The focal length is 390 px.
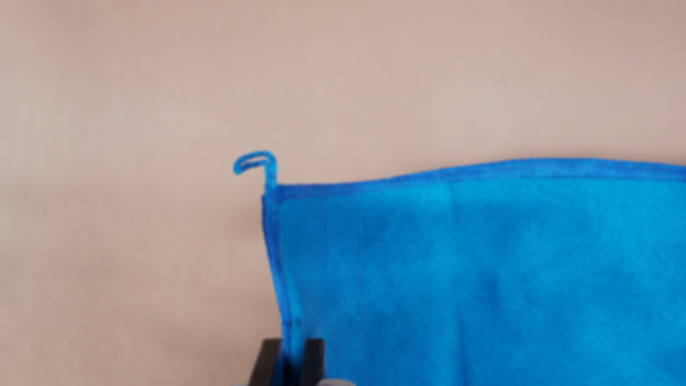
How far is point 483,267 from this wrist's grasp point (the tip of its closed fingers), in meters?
0.147

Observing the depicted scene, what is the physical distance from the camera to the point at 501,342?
24.8 centimetres

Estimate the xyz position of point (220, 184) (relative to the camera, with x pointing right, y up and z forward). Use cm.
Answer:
(-10.4, 0.7, 33.4)

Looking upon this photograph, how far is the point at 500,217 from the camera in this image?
0.803 ft

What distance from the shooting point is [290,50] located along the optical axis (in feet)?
0.984

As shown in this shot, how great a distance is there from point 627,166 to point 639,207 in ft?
0.075

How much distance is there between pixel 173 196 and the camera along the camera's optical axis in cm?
35.6

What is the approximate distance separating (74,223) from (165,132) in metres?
0.161

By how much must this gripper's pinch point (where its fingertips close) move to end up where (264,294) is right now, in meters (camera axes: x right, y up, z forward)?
(-0.047, -0.016, 0.172)

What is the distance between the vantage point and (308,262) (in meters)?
0.171

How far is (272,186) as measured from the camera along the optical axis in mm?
154

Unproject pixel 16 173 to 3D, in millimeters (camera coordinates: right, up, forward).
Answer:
(-373, 22, 448)

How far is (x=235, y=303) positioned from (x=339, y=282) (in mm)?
175

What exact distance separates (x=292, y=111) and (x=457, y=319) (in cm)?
19.0

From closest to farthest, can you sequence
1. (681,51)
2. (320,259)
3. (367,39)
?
(320,259)
(681,51)
(367,39)

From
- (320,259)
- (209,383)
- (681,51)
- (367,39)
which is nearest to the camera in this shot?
(320,259)

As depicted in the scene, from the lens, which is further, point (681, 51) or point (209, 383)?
point (209, 383)

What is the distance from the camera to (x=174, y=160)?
0.353 meters

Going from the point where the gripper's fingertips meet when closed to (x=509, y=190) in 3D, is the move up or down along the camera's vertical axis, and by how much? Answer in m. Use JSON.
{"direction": "up", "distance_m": 0.069}

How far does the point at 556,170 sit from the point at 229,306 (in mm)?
271

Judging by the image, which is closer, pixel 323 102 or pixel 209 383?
pixel 323 102

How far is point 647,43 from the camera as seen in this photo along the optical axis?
21.3 cm

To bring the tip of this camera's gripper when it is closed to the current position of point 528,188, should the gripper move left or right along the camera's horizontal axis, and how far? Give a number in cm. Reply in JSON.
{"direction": "right", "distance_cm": 12.8}

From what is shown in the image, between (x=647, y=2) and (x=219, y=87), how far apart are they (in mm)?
293

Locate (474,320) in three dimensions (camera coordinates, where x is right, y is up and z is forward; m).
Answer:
(0.085, -0.083, 0.254)

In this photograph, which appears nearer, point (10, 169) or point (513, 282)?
point (513, 282)

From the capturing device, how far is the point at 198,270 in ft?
1.147
